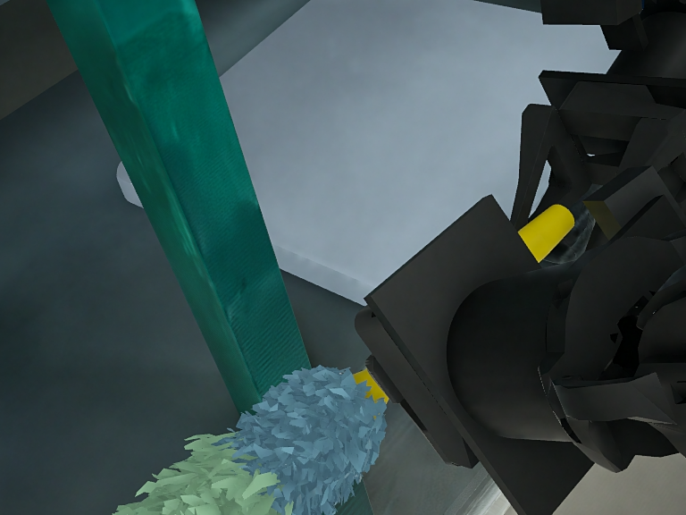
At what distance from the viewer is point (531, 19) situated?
83.4cm

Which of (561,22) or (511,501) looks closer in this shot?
(511,501)

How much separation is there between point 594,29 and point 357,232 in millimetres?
355

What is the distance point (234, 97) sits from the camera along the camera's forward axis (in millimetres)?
827

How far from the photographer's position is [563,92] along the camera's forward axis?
454 mm

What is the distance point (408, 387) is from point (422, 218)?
381 mm

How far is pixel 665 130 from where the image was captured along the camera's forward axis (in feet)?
1.252

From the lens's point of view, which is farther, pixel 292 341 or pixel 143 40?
pixel 292 341

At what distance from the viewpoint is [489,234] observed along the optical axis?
0.287m

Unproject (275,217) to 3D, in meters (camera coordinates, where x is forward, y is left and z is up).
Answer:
(0.689, 0.059, 0.035)

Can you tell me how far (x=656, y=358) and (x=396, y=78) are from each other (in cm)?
66.0

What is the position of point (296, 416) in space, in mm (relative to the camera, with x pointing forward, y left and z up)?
(326, 20, -66)

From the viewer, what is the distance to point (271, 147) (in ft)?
2.486

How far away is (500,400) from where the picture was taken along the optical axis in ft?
0.812

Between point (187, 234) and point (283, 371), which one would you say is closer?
point (187, 234)

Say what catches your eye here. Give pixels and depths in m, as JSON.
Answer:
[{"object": "multicoloured feather duster", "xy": [319, 426], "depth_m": 0.334}]

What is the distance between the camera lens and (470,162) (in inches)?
27.39

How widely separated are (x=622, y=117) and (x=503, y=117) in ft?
1.087
